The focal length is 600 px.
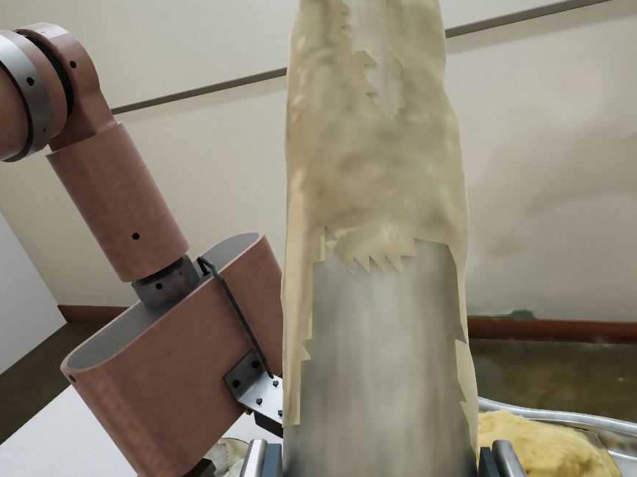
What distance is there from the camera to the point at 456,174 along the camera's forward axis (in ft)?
0.502

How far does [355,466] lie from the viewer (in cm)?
12.1

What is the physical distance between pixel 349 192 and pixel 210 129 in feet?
6.382

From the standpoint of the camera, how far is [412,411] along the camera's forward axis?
0.408 ft

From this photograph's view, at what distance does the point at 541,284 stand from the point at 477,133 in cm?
49.1

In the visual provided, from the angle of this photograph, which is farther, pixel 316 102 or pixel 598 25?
pixel 598 25

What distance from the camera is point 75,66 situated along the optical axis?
0.300 m

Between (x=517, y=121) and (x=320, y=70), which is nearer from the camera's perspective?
(x=320, y=70)

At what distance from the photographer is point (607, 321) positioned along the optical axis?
5.518 feet

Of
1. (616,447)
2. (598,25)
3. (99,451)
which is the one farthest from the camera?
(598,25)

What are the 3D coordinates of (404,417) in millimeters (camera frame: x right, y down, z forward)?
(18, 37, 124)

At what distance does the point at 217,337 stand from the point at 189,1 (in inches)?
65.52

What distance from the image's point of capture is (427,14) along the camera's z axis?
0.169 m

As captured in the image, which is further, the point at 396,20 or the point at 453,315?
the point at 396,20

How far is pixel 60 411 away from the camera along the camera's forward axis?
98.7cm

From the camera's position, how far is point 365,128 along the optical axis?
0.152 metres

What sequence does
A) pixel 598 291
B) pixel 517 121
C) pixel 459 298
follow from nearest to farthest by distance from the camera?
pixel 459 298 → pixel 517 121 → pixel 598 291

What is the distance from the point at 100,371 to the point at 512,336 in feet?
5.670

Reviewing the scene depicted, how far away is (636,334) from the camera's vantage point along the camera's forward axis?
65.06 inches

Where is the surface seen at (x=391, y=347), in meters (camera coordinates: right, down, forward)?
(0.016, 0.024, 0.129)

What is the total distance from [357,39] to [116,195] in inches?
7.66

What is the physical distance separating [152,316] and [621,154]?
55.05 inches

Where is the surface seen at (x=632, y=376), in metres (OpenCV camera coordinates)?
(0.838, 0.367, 1.571)
